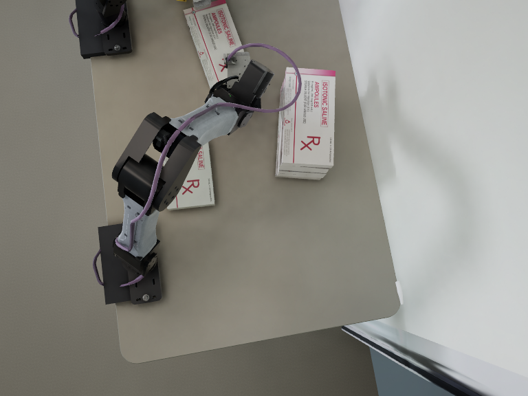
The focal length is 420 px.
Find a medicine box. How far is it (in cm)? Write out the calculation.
Position in the image: (315, 131)
Edge pixels: (307, 167), (311, 68)
Size in pixels = √((311 − 307)² + (167 − 68)²) = 99 px
Physical size ≈ 22.9 cm
Distance = focal length × physical size / size in pixels = 420 × 22.9 / 99 = 97.2 cm
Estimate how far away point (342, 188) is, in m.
1.051
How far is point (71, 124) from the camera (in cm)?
179.2
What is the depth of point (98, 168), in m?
1.767
